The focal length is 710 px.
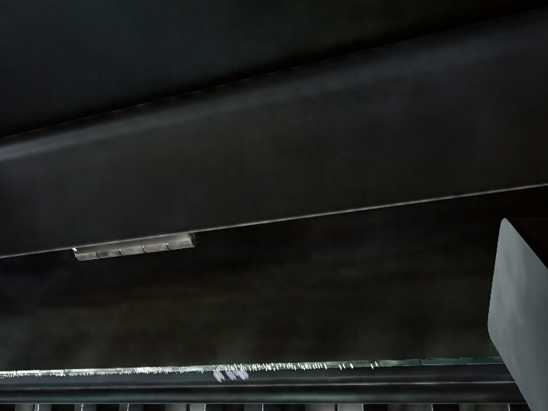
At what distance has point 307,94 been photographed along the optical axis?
149 millimetres

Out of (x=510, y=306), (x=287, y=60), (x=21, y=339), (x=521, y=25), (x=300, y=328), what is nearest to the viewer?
(x=510, y=306)

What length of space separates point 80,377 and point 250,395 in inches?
2.97

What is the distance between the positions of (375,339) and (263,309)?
3.4cm

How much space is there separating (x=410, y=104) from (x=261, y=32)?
0.04m

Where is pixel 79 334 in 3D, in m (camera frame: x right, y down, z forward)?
(-0.068, 0.045, 0.245)

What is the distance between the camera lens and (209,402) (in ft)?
0.95

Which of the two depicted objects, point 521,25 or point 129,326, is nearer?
point 521,25

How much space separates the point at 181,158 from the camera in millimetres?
170

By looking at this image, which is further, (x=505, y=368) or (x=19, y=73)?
(x=505, y=368)

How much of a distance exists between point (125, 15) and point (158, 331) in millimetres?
108

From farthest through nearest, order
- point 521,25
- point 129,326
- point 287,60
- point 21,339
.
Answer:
point 21,339
point 129,326
point 287,60
point 521,25

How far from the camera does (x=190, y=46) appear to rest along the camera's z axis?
164 mm

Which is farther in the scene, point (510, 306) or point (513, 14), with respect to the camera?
point (513, 14)

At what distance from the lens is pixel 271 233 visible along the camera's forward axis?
0.607ft

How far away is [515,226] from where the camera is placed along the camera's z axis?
0.355 feet

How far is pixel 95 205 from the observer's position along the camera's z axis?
0.19 m

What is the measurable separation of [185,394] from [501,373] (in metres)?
0.13

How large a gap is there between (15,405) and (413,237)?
0.905 ft

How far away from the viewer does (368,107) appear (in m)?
0.15

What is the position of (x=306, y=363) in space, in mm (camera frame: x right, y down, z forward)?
(10, 50, 226)

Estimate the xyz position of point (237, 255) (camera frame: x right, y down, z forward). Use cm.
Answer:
(-1.0, 1.4, 19.3)

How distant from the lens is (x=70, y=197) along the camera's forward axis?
189 mm
